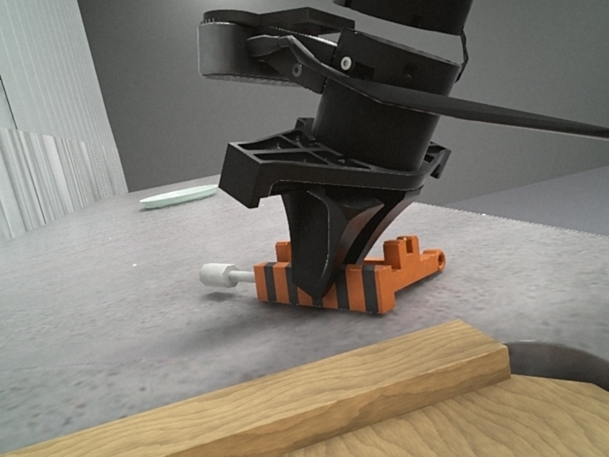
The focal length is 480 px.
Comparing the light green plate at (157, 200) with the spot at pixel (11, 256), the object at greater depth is the light green plate at (157, 200).
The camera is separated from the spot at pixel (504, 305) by 23 cm.
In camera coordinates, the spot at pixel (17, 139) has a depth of 129 cm.
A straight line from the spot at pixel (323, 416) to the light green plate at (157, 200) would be 101 cm long.
